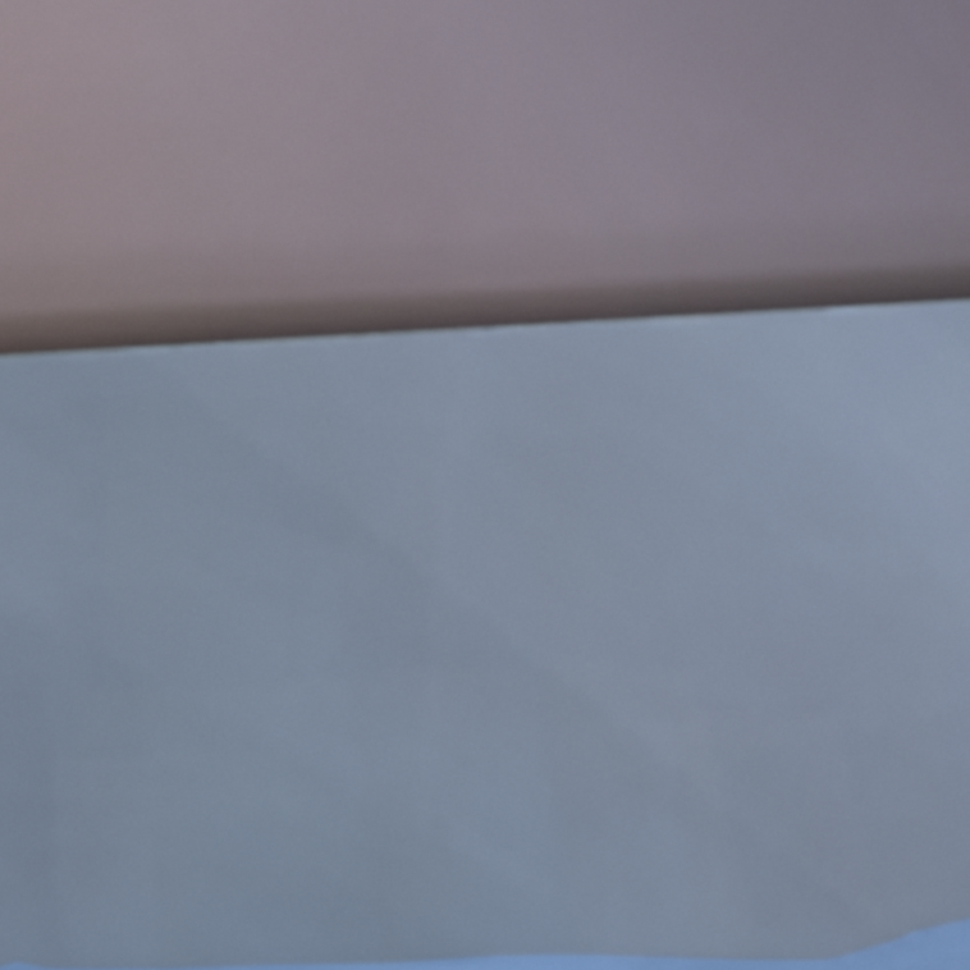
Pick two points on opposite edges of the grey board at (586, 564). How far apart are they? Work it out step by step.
Physical size ≈ 7.4 cm
Endpoints: (572, 321), (609, 955)
Size in pixels = √((609 − 572)² + (955 − 321)²) = 635 px
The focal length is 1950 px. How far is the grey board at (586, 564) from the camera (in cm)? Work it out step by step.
Distance from the camera = focal length × physical size ÷ size in pixels = 1950 × 7.4 ÷ 635 = 22.7 cm
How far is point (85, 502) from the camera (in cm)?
21.6
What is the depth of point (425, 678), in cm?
22.2
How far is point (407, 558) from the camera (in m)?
0.222
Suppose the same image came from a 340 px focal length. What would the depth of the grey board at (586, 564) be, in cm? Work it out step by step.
Distance from the camera = focal length × physical size ÷ size in pixels = 340 × 7.4 ÷ 635 = 4.0 cm
